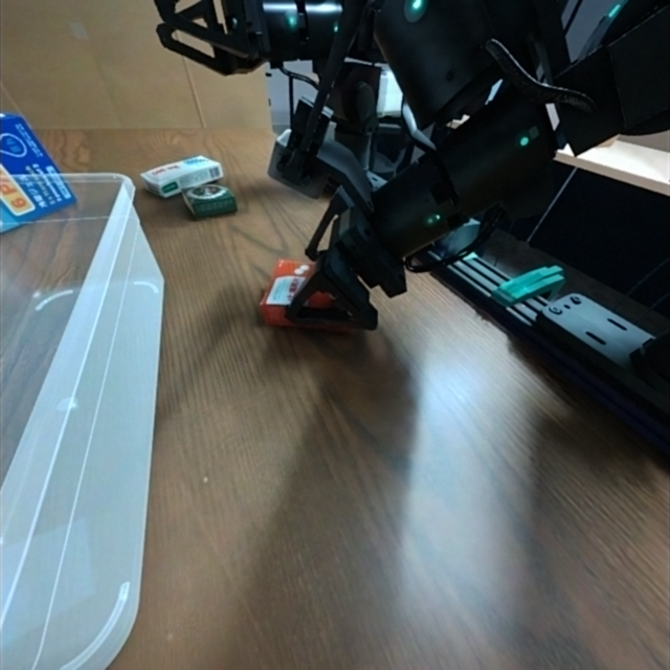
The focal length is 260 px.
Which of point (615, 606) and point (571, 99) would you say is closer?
point (571, 99)

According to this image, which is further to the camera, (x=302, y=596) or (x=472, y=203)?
(x=472, y=203)

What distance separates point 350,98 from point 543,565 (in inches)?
20.85

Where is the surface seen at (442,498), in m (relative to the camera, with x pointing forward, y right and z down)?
(0.169, 0.069, 0.105)

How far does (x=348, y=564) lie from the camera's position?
14.4 centimetres

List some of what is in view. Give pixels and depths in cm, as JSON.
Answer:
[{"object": "small dark green box", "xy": [222, 196], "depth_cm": 39.1}, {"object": "white box", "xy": [197, 166], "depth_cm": 45.5}]

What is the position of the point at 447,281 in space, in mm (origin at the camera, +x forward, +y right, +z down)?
(331, 141, -68)

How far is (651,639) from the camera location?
134mm

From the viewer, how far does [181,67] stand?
0.672 meters

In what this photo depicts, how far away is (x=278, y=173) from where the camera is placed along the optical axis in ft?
0.603

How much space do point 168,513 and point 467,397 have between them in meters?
0.225

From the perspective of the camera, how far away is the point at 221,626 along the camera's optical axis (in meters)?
0.125

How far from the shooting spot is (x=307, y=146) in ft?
0.519

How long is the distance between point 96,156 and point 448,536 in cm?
82.8

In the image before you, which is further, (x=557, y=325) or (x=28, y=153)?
(x=28, y=153)

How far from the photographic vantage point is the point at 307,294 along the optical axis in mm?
197

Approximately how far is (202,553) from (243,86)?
1.036 m

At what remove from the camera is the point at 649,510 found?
0.174 metres
